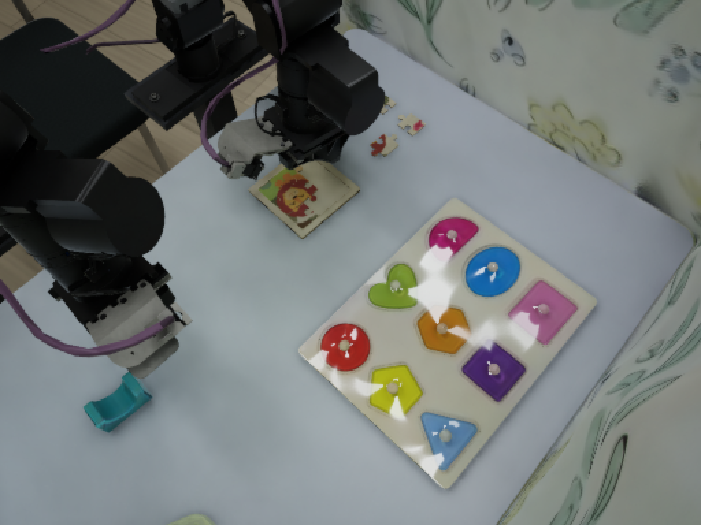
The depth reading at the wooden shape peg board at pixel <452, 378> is 63.4 centimeters.
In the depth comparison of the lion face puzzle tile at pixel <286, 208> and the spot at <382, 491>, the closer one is the spot at <382, 491>.
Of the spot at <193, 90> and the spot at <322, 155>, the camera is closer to the spot at <322, 155>.
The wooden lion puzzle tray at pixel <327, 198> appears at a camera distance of 75.8 centimeters.
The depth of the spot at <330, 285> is 70.2 centimeters.
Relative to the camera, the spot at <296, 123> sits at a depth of 64.0 centimeters.
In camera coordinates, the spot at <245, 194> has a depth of 76.6 centimeters.
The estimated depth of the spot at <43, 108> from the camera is 120.8 centimeters.
